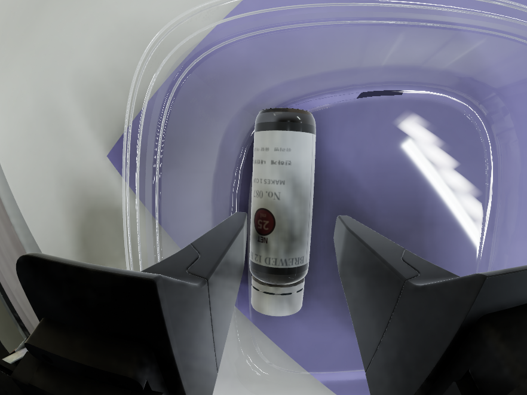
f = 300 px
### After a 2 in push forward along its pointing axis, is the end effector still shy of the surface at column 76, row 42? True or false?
true

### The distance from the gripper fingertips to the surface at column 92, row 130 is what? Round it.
5 in

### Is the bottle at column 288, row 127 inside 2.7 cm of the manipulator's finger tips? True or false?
false

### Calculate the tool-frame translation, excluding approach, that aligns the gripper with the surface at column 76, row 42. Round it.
left: 5 in, up: 3 in

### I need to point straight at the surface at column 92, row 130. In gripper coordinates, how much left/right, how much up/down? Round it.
left: 4 in, up: 1 in

